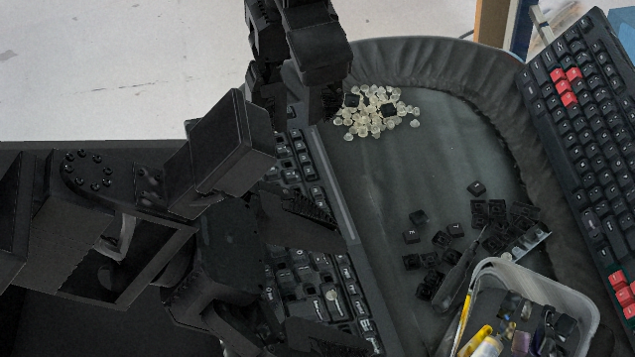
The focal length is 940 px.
The loose keycap at <526, 208> and the yellow cylinder at <468, 352> are 19.1 centimetres apart.
The camera is separated from the upturned space bar at <526, 245> by 96.3 centimetres.
Measured from the camera, the surface at <36, 348> is 108.5 centimetres away.
In this image, the depth of the yellow cylinder at <468, 352> is roughly 87.3 centimetres.
The loose keycap at <526, 208> has a depth from the camera of 98.8 centimetres.
Taking depth into account, the long screwdriver at <458, 273> and the upturned space bar at <526, 245> are 8.8 centimetres apart.
